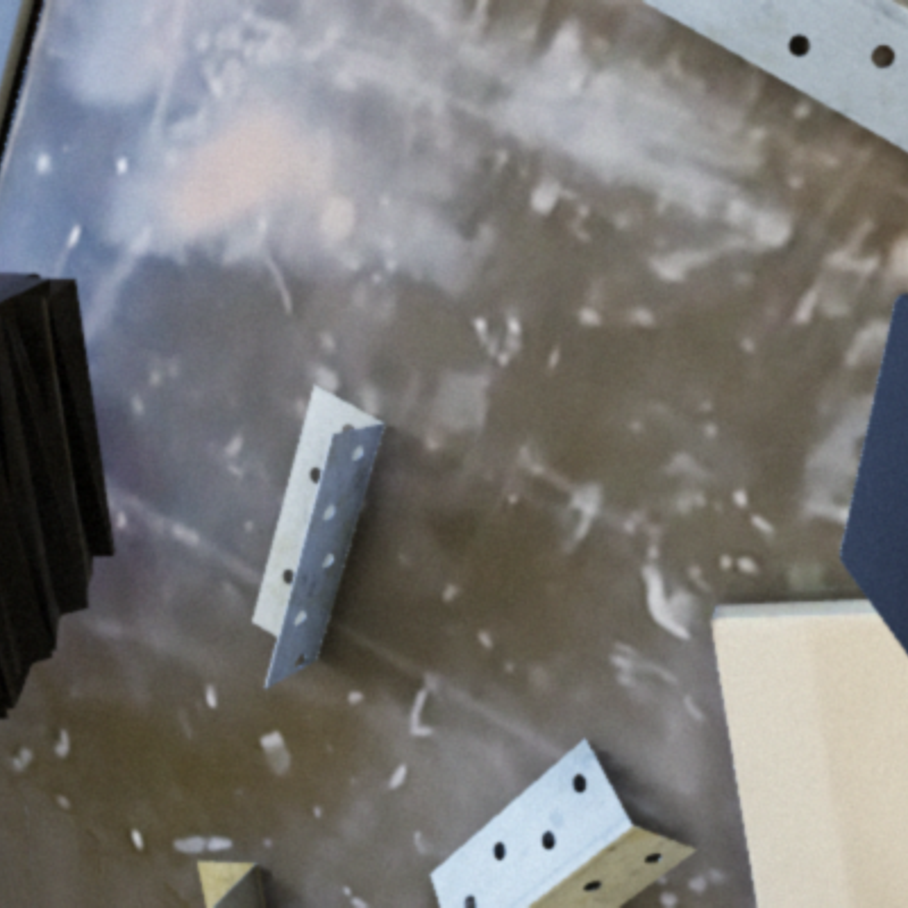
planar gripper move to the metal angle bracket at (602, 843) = 1.7 inches right, 7.5 inches down.
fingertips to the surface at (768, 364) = 7.7 inches.
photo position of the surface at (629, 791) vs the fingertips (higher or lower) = Lower.
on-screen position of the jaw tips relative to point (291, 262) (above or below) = Below.
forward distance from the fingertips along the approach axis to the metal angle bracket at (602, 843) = 4.8 inches.
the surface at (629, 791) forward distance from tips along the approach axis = 5.5 inches.
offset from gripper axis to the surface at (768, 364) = 3.4 inches right, 2.0 inches down.
